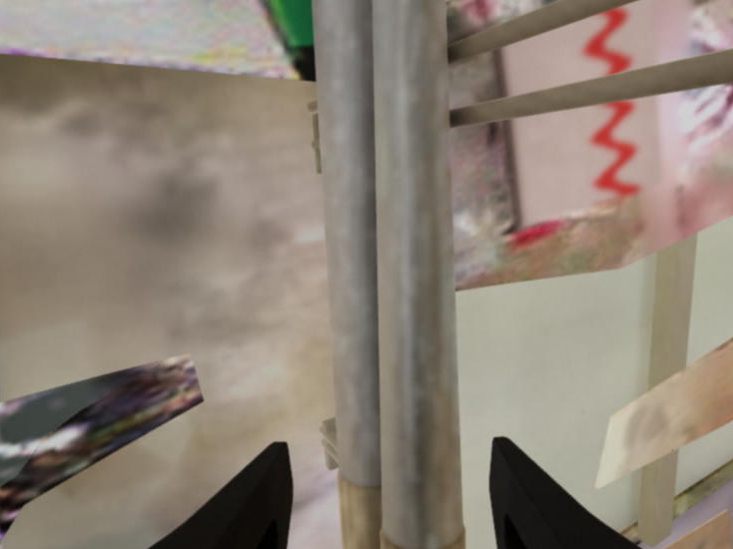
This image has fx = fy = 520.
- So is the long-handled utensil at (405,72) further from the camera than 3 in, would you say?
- yes
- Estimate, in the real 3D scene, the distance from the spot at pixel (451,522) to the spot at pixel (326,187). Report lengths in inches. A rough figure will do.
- Around 4 in.
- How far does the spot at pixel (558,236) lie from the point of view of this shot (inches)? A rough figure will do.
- 7 in from the camera.
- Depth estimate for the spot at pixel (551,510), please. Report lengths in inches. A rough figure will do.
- It's roughly 3 in from the lens.
